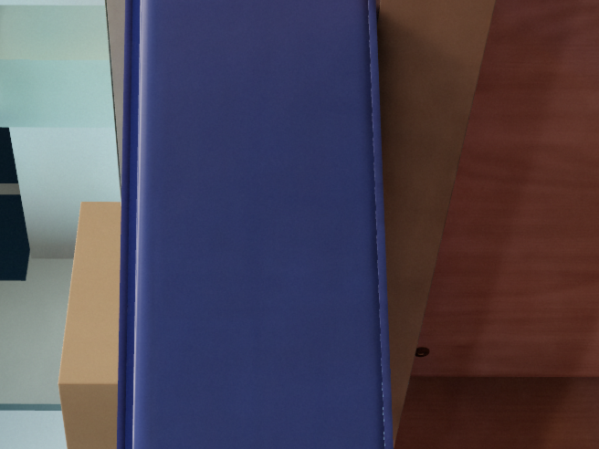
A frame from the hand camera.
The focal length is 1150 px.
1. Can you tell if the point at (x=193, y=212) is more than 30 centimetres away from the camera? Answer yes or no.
No
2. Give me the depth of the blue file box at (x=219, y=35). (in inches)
6.8
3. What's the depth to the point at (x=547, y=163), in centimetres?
76.1
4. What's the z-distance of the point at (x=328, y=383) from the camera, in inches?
6.3
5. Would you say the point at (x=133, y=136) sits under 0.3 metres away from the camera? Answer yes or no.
Yes
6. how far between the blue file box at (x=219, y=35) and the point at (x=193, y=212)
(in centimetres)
2.8
